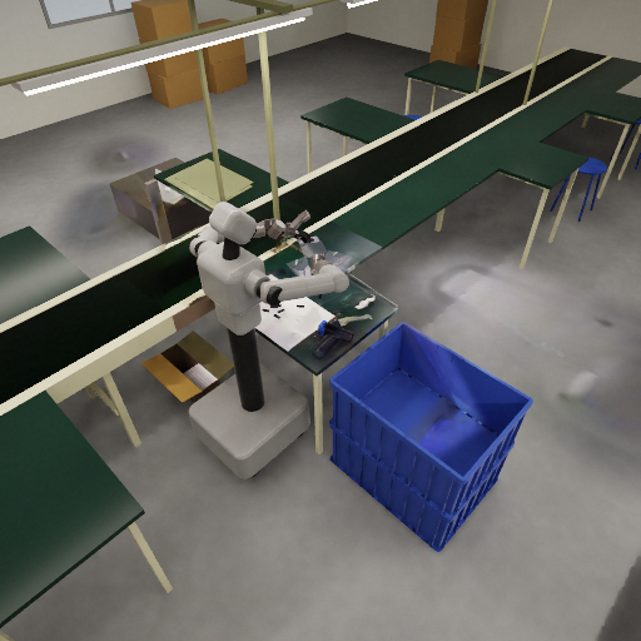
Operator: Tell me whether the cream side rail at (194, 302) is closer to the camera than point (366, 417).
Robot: no
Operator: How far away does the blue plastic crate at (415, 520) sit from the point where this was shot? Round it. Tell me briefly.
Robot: The depth is 8 feet.
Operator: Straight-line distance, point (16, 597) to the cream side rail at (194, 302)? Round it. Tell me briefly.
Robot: My estimate is 5 feet.
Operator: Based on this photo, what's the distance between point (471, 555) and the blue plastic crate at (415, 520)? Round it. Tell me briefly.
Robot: I get 1 foot.
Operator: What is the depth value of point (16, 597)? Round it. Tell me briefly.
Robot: Its depth is about 5 feet.
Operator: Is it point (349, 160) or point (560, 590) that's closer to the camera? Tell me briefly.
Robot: Point (560, 590) is nearer.
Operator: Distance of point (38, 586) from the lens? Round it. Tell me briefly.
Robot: 5 feet, roughly.
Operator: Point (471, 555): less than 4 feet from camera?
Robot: no
